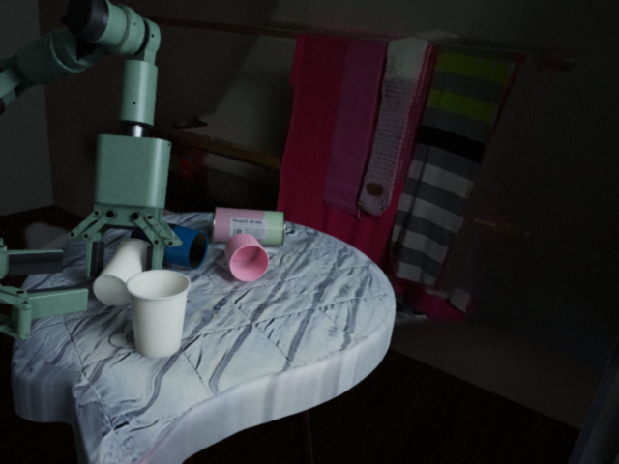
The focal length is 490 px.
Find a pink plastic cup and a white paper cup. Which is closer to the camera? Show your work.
Pink plastic cup: pixel (245, 249), depth: about 82.3 cm
White paper cup: pixel (153, 327), depth: about 55.0 cm
Comparison: 55.0 < 82.3
Closer to the camera: white paper cup
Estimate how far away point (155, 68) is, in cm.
67.4
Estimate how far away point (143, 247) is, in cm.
70.0
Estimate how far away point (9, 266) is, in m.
0.502
